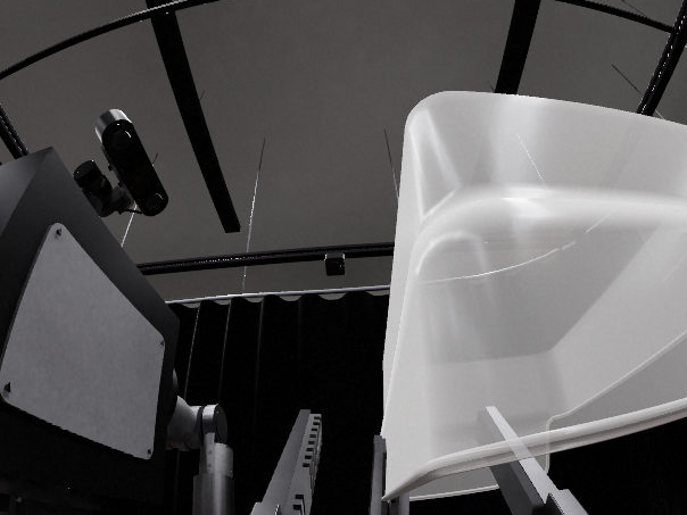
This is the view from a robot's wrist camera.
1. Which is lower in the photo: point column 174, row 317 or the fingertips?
the fingertips
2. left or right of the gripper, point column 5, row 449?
left
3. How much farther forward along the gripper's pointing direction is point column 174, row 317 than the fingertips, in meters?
~0.315 meters
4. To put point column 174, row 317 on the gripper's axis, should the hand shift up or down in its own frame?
down
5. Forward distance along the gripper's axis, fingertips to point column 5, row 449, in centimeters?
~1.7 centimeters
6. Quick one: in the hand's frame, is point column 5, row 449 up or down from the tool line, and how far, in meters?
0.054 meters down
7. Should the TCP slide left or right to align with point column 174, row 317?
left
